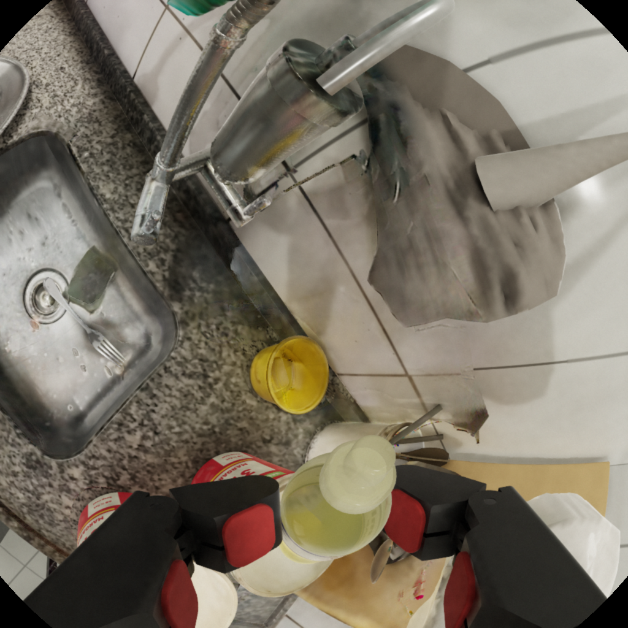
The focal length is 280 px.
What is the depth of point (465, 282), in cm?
16.6
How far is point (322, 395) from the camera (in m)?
0.446
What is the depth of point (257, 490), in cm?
12.0
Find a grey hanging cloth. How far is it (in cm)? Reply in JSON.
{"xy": [459, 182], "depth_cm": 17.7}
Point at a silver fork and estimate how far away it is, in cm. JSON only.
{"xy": [53, 291], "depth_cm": 33.3}
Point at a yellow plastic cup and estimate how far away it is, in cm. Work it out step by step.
Location: (306, 394)
Endpoints: (256, 394), (327, 361)
Apparent size = sqrt((327 - 256)**2 + (394 - 361)**2) = 78 px
Actual size ~ 12.8 cm
Distance = focal length * actual size / apparent size = 280 * 12.8 / 78 = 45.9 cm
